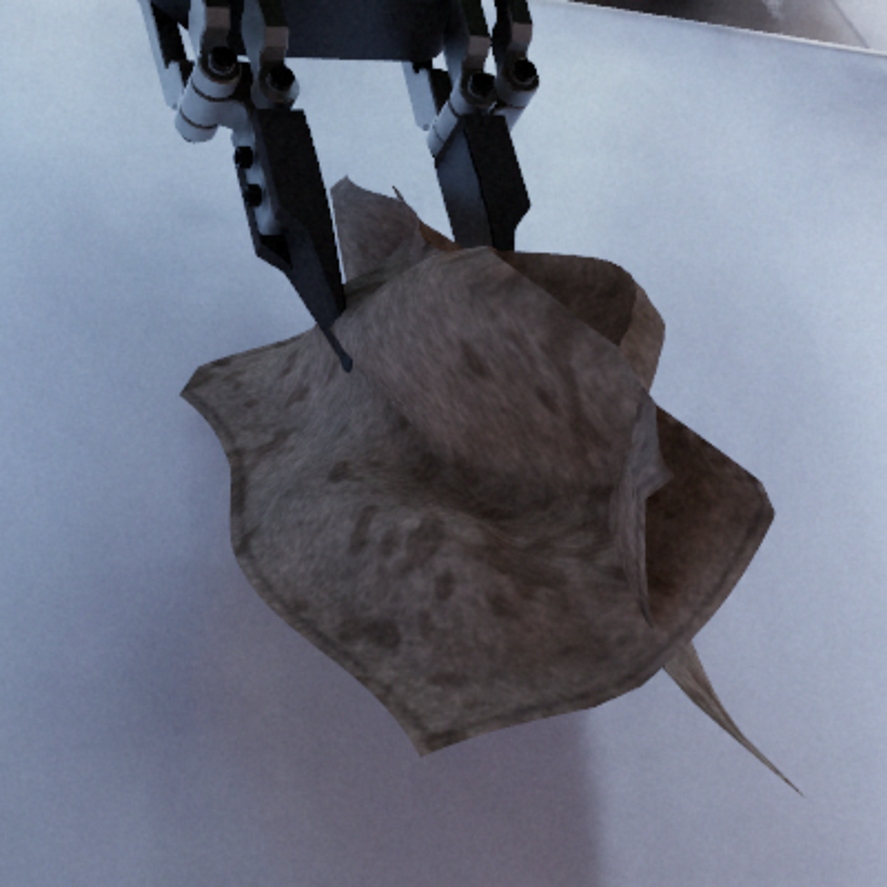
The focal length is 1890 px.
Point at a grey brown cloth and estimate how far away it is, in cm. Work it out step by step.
Position in the image: (464, 435)
Endpoints: (368, 691), (656, 403)
Apparent span = sqrt((656 - 368)**2 + (691 - 403)**2) = 407 px
True span ~ 7.1 cm
Distance from the camera = focal length * true span / apparent span = 1890 * 7.1 / 407 = 33.0 cm
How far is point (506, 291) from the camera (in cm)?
33.7
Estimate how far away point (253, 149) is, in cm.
41.8
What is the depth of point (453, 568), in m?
0.327
